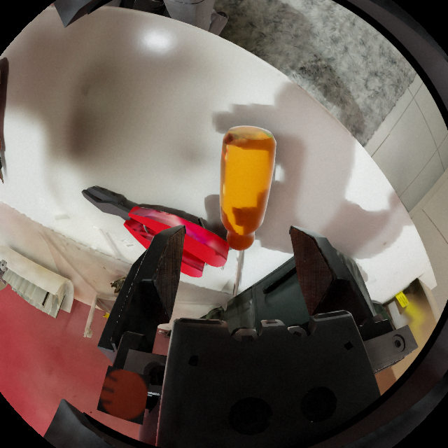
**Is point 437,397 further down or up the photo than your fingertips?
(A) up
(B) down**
(B) down

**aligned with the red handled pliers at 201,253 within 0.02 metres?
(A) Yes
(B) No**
(B) No

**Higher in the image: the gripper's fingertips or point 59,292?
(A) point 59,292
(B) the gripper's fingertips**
(B) the gripper's fingertips

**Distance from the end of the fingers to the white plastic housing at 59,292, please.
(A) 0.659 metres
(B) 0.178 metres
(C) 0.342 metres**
(C) 0.342 metres

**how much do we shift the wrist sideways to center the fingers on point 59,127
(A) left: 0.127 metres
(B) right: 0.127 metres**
(A) left: 0.127 metres

